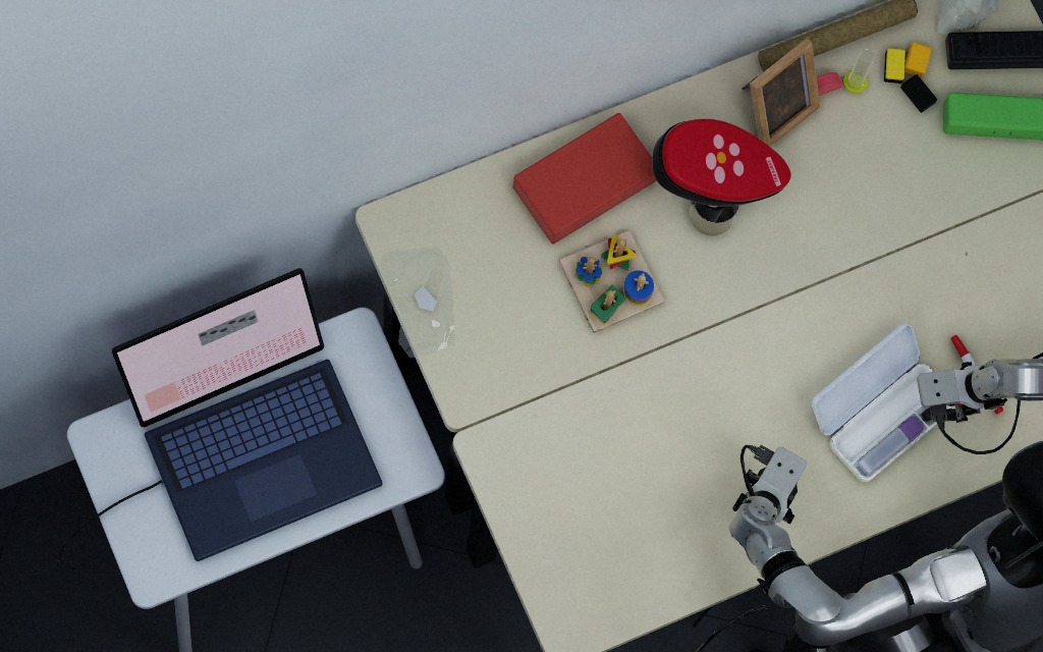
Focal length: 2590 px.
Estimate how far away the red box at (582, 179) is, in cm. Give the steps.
Actual span ≈ 20.5 cm
Edge pixels: (529, 212), (641, 143)
Apparent span = sqrt((641 - 529)^2 + (212 - 143)^2) = 132 px
Distance from the camera = focal length * actual span / apparent span = 2590 * 20.5 / 132 = 402.2 cm
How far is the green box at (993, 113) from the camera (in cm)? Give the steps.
Actual span ≈ 6.8 cm
Edge pixels: (992, 137), (994, 94)
Apparent span = sqrt((994 - 992)^2 + (137 - 94)^2) = 43 px
Distance from the camera = focal length * actual span / apparent span = 2590 * 6.8 / 43 = 409.6 cm
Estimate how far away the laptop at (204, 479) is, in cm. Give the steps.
Actual span ≈ 22.2 cm
Edge pixels: (179, 418), (232, 547)
Apparent span = sqrt((232 - 179)^2 + (547 - 418)^2) = 139 px
Distance from the camera = focal length * actual span / apparent span = 2590 * 22.2 / 139 = 413.7 cm
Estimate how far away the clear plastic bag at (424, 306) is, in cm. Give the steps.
Actual span ≈ 16.8 cm
Edge pixels: (408, 249), (438, 350)
Apparent span = sqrt((438 - 408)^2 + (350 - 249)^2) = 105 px
Distance from the camera = focal length * actual span / apparent span = 2590 * 16.8 / 105 = 414.4 cm
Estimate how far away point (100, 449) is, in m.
4.028
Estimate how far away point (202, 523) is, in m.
3.989
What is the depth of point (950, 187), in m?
4.077
